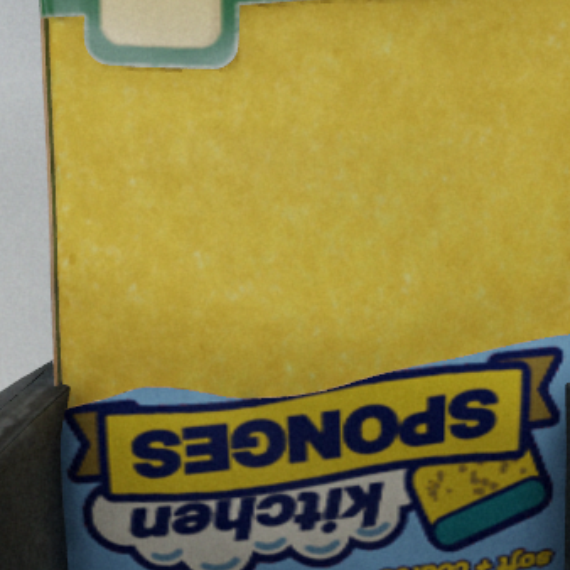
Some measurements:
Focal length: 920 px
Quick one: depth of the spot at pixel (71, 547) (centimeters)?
About 12.6 centimeters.
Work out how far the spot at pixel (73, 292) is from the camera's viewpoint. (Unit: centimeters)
11.9 centimeters or so.
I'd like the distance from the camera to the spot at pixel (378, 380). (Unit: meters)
Somewhere near 0.119 meters.
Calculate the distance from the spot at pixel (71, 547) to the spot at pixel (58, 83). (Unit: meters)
Around 0.061 meters, point to point.
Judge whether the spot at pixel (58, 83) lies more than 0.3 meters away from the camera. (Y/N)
N
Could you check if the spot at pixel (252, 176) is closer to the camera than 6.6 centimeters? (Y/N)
N
